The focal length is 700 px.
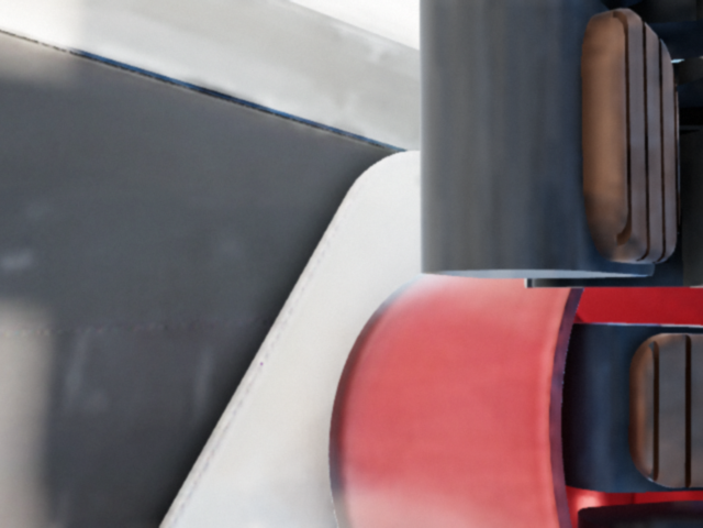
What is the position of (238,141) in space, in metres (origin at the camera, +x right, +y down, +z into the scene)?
(-0.025, -0.027, 0.156)

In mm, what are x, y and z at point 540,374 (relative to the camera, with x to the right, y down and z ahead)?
(21, 12, 78)

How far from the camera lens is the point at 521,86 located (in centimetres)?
4.4

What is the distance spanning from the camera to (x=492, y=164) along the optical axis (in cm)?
4.4

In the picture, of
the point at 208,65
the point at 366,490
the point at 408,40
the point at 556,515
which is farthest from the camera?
the point at 408,40

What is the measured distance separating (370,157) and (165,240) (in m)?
0.06

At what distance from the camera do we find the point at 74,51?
142 millimetres

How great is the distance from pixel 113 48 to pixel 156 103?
1.4 centimetres

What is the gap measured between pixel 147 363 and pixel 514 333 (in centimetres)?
7.4

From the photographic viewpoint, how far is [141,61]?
148mm

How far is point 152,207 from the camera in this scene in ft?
0.46

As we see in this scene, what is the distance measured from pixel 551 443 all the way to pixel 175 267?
0.09m

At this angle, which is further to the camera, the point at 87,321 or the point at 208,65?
the point at 208,65

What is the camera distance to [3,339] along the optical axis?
0.390 ft

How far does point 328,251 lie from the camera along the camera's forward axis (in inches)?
6.01

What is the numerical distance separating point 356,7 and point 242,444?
15.8 centimetres

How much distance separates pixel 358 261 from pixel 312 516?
55 mm

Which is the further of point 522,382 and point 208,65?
point 208,65

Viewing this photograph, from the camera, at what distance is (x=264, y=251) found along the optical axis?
0.494 feet

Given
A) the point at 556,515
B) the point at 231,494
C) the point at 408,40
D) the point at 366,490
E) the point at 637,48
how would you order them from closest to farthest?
1. the point at 637,48
2. the point at 556,515
3. the point at 366,490
4. the point at 231,494
5. the point at 408,40

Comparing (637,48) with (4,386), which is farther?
(4,386)

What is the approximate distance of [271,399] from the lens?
0.14 metres

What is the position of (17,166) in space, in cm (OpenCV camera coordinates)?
(-6.2, -1.8, 12.9)
